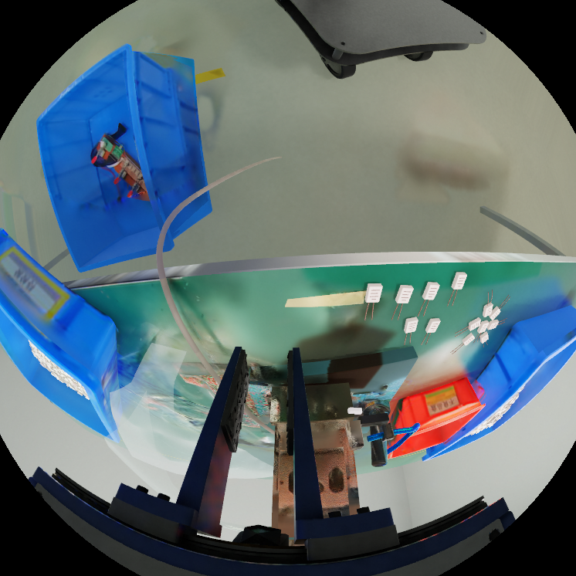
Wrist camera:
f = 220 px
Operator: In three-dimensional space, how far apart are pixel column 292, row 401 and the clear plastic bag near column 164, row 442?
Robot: 242mm
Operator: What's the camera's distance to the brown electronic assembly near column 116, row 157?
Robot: 472mm
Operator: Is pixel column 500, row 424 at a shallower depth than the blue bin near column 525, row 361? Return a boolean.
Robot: false
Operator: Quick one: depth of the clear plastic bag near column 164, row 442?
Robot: 201mm
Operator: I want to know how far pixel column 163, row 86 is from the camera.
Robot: 315mm
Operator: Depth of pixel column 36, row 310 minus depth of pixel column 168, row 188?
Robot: -312mm
